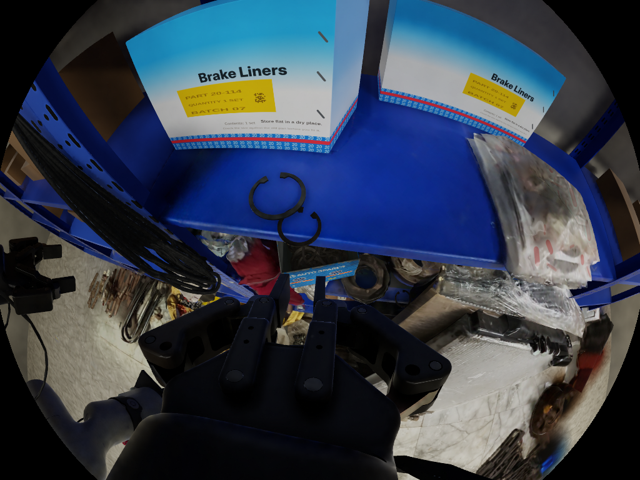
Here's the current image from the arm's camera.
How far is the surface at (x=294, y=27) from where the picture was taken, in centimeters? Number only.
13.5

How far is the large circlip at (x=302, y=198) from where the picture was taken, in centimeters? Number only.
24.3

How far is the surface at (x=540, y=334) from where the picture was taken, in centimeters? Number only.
37.4

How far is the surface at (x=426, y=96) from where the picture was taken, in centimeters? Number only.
30.1

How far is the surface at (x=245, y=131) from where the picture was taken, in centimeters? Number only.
25.5

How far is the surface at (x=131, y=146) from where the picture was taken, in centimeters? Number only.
30.7

